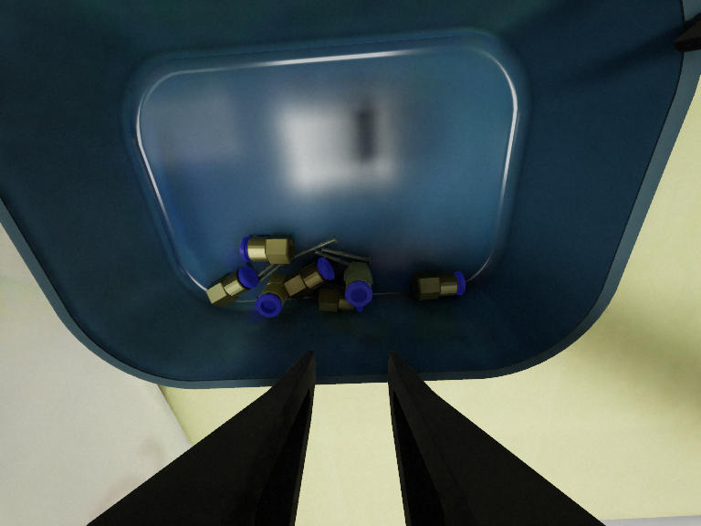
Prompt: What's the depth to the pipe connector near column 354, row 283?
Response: Its depth is about 0.142 meters.

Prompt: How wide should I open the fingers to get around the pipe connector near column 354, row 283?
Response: Approximately 0.015 meters.

